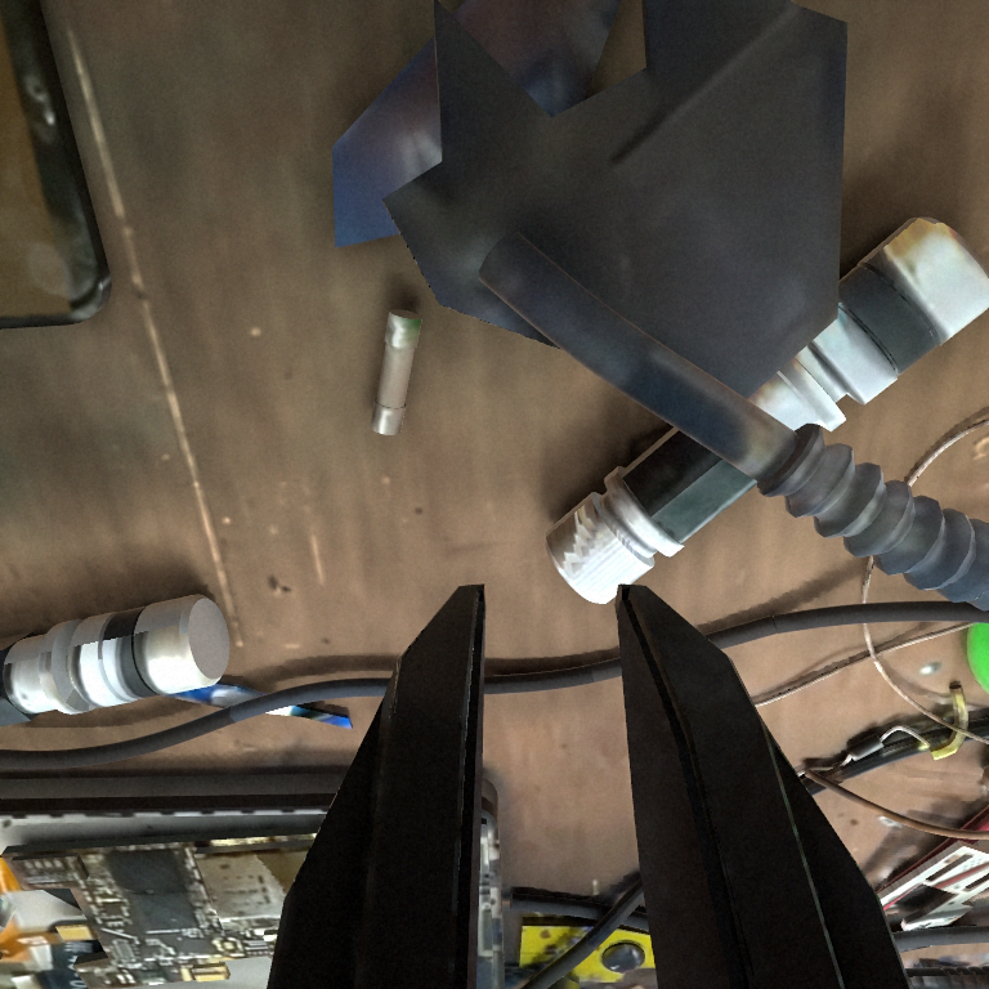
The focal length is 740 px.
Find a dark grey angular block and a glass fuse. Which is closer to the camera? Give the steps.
Dark grey angular block: pixel (587, 223), depth ~ 6.9 cm
Glass fuse: pixel (406, 336), depth ~ 11.4 cm
Comparison: 6.9 < 11.4
Closer: dark grey angular block
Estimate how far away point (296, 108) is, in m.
0.105
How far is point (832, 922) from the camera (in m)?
0.062
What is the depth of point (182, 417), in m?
0.125
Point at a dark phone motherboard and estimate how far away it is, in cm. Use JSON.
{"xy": [177, 911], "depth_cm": 16.2}
